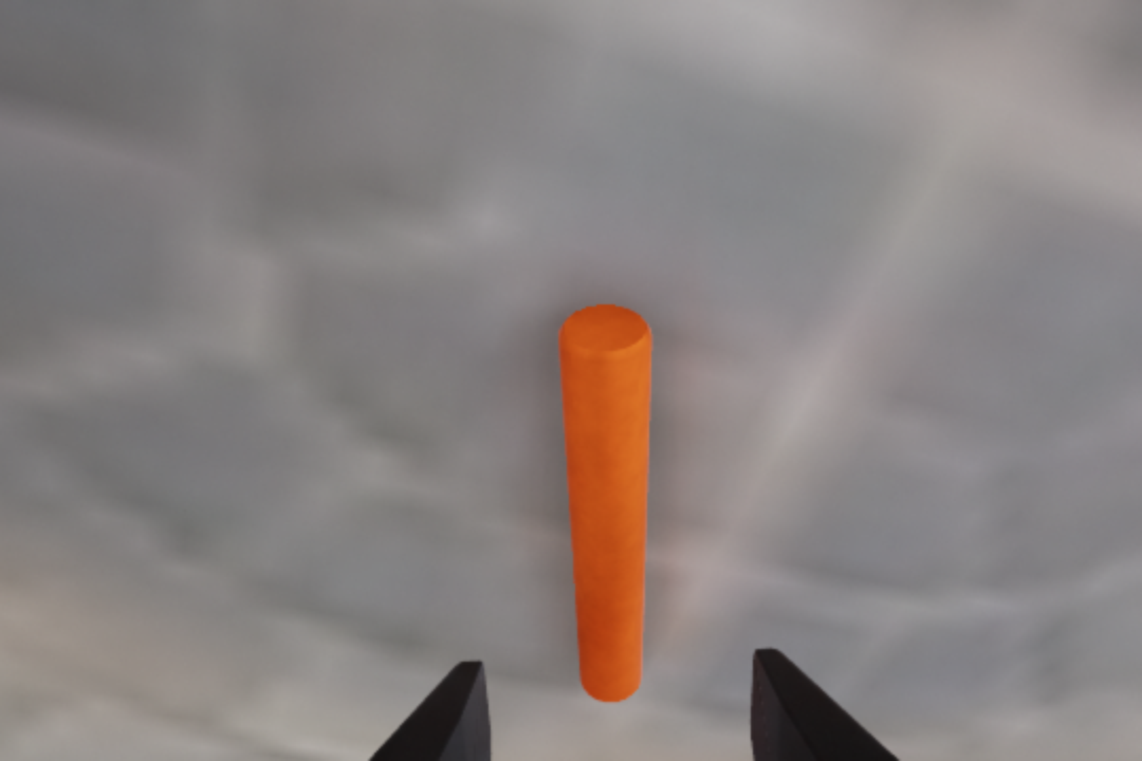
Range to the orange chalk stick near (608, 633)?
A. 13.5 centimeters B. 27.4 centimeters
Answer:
A
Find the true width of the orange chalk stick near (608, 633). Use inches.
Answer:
0.4 inches
